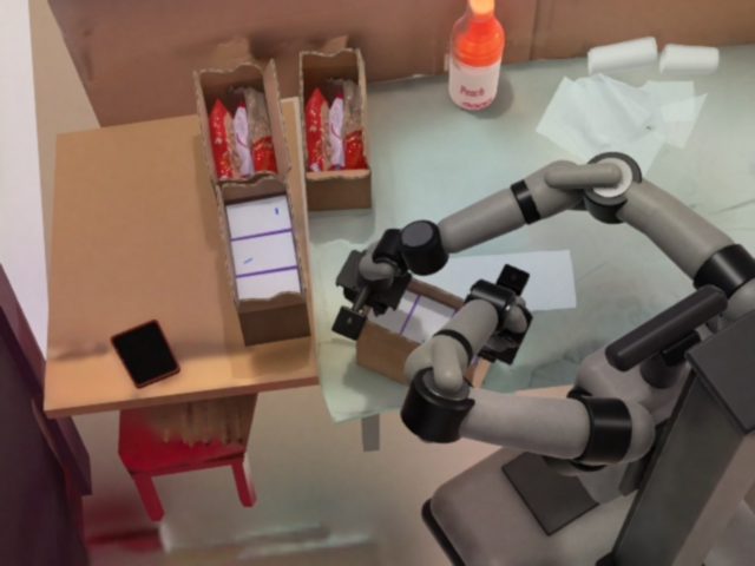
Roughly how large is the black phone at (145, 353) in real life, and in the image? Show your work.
Physical size ~ 8.1 cm
Endpoints: (122, 365), (168, 343)
Size in the image = sqrt((168 - 122)**2 + (365 - 343)**2) = 51 px
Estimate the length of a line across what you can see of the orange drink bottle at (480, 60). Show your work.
Physical size ~ 8.2 cm
Endpoints: (450, 59), (500, 62)
Size in the image = sqrt((500 - 450)**2 + (62 - 59)**2) = 50 px
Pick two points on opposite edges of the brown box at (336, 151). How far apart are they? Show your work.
Physical size ~ 26.0 cm
Endpoints: (330, 54), (340, 209)
Size in the image = sqrt((340 - 330)**2 + (209 - 54)**2) = 155 px
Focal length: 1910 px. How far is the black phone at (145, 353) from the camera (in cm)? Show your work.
Distance from the camera = focal length * physical size / size in the image = 1910 * 8.1 / 51 = 303.4 cm
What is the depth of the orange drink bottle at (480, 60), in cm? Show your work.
Distance from the camera = focal length * physical size / size in the image = 1910 * 8.2 / 50 = 313.2 cm
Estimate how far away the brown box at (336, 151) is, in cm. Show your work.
Distance from the camera = focal length * physical size / size in the image = 1910 * 26.0 / 155 = 320.4 cm
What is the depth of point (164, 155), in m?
3.202
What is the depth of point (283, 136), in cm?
299.3
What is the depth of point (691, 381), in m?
2.420
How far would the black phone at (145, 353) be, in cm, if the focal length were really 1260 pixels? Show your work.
Distance from the camera = focal length * physical size / size in the image = 1260 * 8.1 / 51 = 200.1 cm
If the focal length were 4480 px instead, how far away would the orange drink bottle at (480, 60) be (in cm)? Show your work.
Distance from the camera = focal length * physical size / size in the image = 4480 * 8.2 / 50 = 734.7 cm
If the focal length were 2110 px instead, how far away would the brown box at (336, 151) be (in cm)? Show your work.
Distance from the camera = focal length * physical size / size in the image = 2110 * 26.0 / 155 = 353.9 cm
